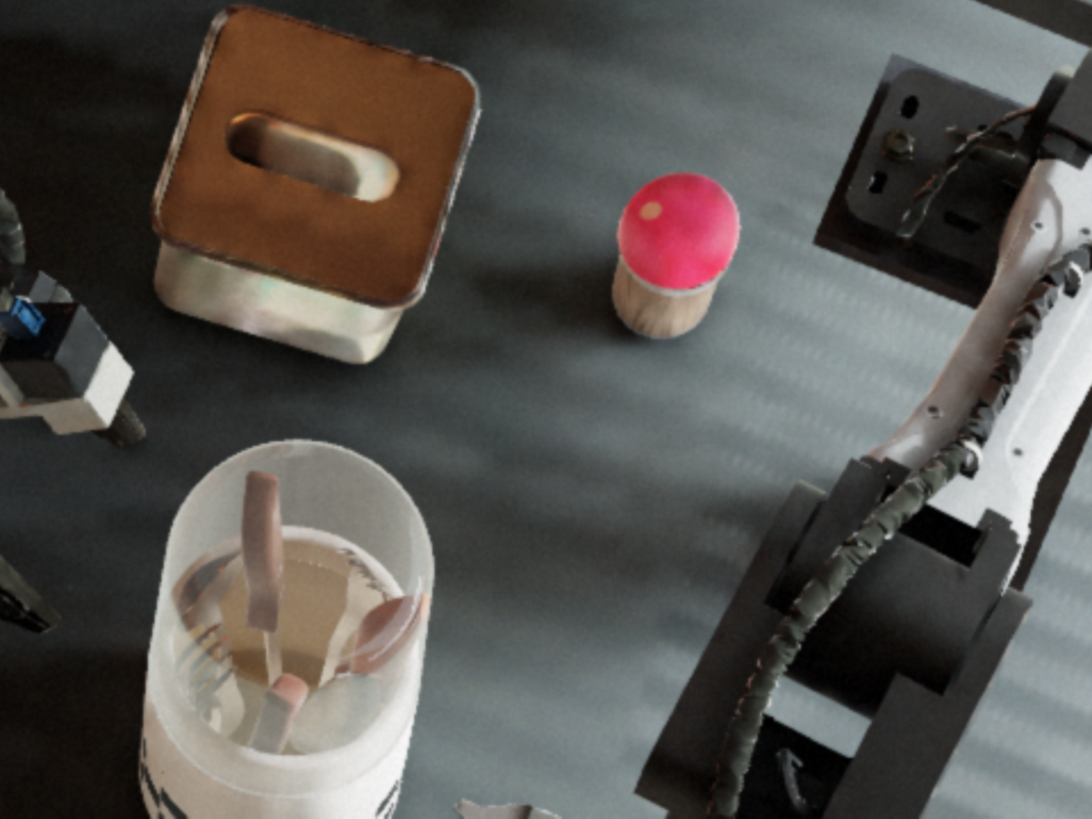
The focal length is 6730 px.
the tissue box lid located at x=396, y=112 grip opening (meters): 0.12
